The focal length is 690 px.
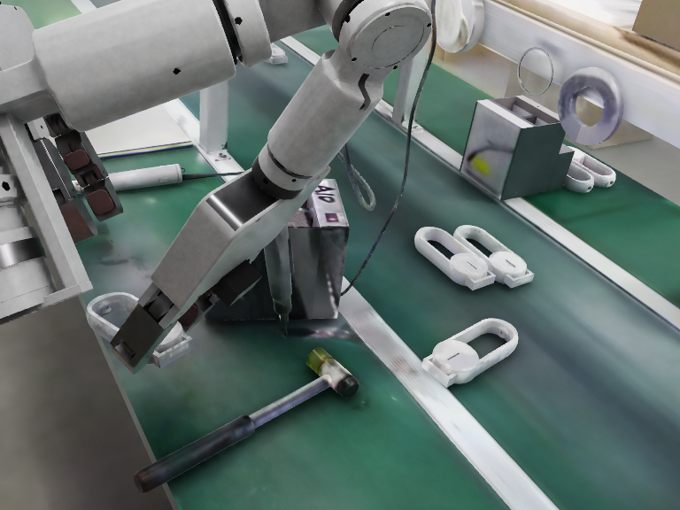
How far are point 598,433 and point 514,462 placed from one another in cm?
13.3

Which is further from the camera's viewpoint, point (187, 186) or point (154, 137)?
point (154, 137)

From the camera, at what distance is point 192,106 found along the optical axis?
5.011 feet

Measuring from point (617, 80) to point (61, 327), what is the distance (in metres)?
1.77

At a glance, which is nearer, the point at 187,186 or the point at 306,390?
the point at 306,390

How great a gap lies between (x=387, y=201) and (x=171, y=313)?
2.320ft

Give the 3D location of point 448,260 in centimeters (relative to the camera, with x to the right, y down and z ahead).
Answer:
(17.1, 0.9, 109.1)

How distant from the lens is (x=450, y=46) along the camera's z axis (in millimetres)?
751

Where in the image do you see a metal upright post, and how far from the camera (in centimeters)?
(209, 125), 131.1 centimeters

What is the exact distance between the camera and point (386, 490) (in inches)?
29.60

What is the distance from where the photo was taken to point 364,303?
1.01 m

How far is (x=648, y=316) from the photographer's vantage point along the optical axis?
1.07 metres

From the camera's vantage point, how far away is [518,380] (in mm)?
921

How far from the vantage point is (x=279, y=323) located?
95.8cm

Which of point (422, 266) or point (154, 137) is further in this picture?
point (154, 137)

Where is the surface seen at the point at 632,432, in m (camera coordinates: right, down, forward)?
(0.365, 0.222, 0.866)

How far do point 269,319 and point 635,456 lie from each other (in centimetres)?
49.1

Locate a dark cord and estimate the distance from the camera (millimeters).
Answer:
(348,166), 716 millimeters

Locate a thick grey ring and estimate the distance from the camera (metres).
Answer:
(600, 133), 0.618 metres

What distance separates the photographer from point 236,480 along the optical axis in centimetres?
74.1

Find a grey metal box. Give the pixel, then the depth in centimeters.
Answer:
[519,156], 126.2 centimeters
